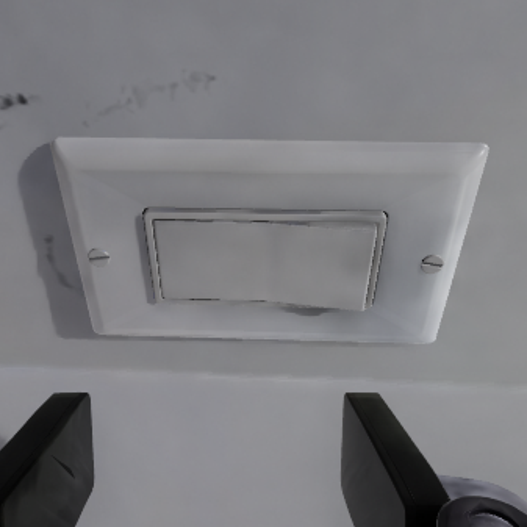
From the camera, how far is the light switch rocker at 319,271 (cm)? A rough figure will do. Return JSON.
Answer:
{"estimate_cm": 15}
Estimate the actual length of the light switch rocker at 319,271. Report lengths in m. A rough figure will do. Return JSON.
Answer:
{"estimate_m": 0.06}
